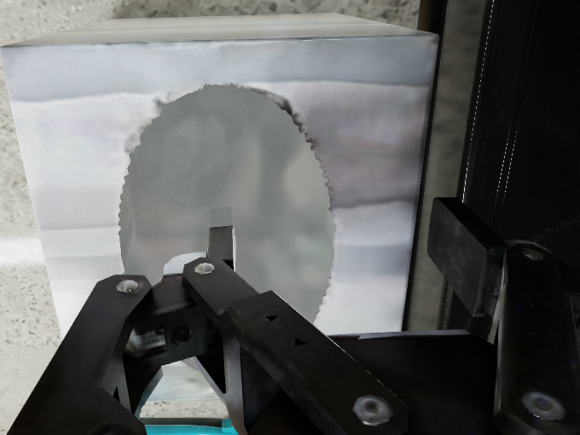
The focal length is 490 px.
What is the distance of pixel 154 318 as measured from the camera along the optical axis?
111mm

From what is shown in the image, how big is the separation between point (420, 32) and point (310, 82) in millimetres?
31

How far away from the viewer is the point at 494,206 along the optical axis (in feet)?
0.76

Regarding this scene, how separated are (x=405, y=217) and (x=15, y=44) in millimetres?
116

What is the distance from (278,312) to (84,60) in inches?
3.12

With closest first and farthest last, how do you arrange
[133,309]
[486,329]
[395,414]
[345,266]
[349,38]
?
1. [395,414]
2. [133,309]
3. [349,38]
4. [345,266]
5. [486,329]

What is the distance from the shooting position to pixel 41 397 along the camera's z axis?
80 mm

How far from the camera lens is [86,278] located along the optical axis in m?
0.14

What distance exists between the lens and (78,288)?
14.6 cm

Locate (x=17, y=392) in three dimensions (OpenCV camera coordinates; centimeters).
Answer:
(-18.6, 12.0, 32.0)

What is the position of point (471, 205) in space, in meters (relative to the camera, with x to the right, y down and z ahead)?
(0.080, -0.005, 0.231)

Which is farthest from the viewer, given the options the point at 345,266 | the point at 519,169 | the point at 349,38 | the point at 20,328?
the point at 20,328

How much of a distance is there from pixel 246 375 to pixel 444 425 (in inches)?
1.51

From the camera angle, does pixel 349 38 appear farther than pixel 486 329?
No

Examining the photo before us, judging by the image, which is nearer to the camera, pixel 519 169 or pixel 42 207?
pixel 42 207

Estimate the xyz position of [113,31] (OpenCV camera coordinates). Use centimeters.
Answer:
(-5.8, -6.1, 15.5)

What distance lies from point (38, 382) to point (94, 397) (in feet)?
0.04

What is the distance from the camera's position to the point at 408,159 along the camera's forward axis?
0.14 metres

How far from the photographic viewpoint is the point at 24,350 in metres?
0.31

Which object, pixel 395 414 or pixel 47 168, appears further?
pixel 47 168

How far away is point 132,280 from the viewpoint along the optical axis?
0.375 feet

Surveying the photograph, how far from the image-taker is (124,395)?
9.9cm
